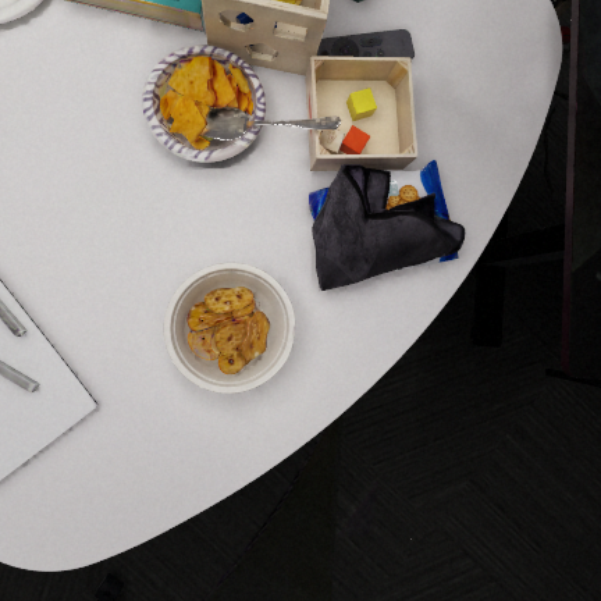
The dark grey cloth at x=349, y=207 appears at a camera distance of 24 inches.
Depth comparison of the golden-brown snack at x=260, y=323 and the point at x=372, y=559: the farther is the point at x=372, y=559.
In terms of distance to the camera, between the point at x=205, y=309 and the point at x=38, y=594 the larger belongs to the point at x=38, y=594.
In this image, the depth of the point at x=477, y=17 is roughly 27 inches.
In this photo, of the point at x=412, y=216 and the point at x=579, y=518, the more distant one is the point at x=579, y=518.
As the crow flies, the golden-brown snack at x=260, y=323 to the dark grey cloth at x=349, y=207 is 7 inches.
